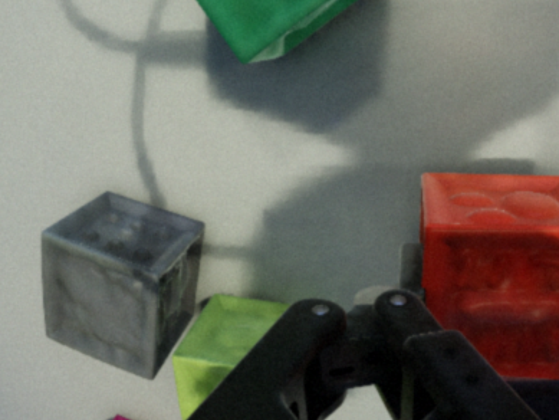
### The point at (36, 227): more than 10 centimetres from the lens or not?
Yes

### The point at (10, 104): more than 50 centimetres from the lens or not?
No

### The grey building block at (89, 268): more than 26 centimetres from the lens or not?
No

### The point at (35, 184): more than 60 centimetres from the lens or not?
No

### The point at (421, 403): more than 20 centimetres from the lens or not?
No

